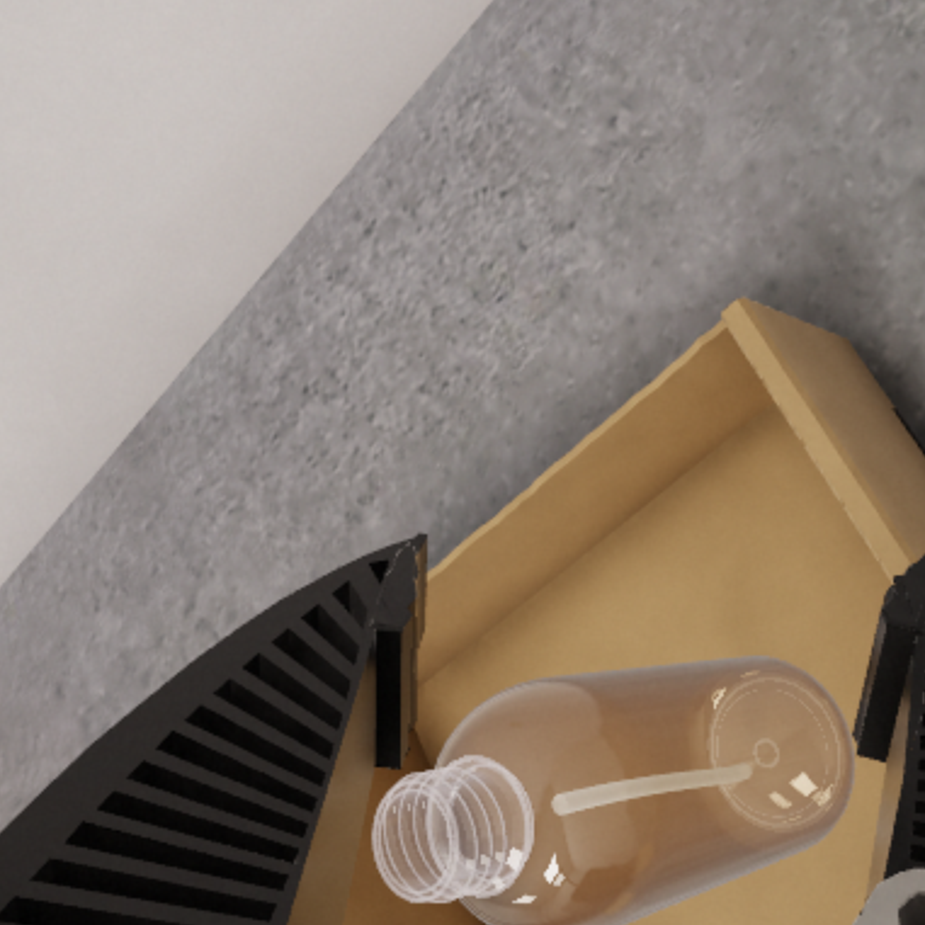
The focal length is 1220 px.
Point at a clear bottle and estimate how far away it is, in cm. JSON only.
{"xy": [591, 816], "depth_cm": 17.0}
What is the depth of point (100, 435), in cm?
39.3
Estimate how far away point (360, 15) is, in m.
0.315
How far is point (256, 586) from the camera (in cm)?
35.1
